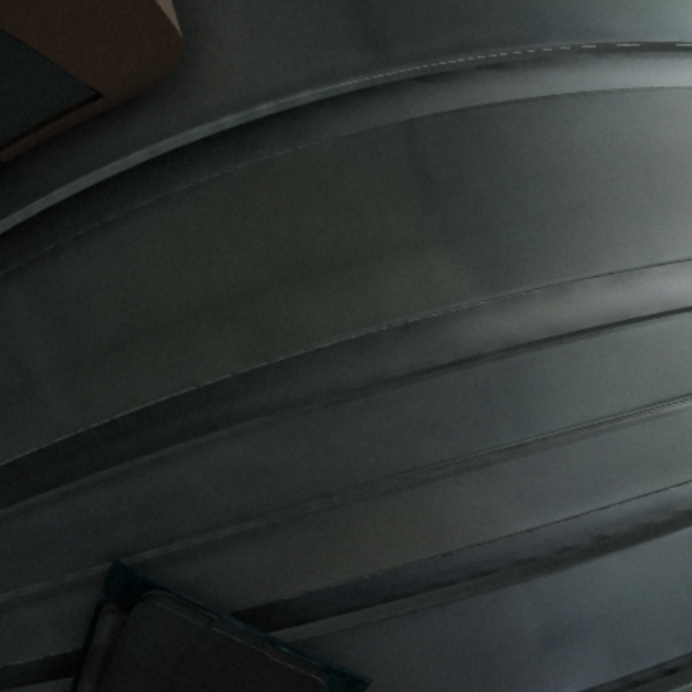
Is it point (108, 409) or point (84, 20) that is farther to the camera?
point (108, 409)

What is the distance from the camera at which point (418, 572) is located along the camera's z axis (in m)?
0.101

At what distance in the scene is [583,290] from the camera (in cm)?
9.7

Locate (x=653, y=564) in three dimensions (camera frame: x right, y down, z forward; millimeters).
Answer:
(58, 38, 92)

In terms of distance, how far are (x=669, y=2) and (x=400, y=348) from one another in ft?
0.276

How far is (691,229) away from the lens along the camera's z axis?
0.088 meters

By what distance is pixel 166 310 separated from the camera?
0.090m

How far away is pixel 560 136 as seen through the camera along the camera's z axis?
0.087 m

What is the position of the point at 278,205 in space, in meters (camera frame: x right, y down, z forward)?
(-0.010, -0.022, 0.088)

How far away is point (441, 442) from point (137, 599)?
6.0cm

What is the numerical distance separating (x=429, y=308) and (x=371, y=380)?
17mm

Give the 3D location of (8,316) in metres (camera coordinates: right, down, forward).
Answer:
(-0.058, -0.009, 0.090)

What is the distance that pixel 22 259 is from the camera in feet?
0.320

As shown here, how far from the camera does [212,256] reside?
3.51 inches

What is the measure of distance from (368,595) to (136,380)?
58 millimetres

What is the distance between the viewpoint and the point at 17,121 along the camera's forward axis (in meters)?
0.077

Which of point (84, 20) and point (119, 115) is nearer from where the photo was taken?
point (84, 20)

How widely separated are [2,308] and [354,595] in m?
0.084

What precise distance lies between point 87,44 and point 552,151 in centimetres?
6.9

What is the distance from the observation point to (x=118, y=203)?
0.097 m
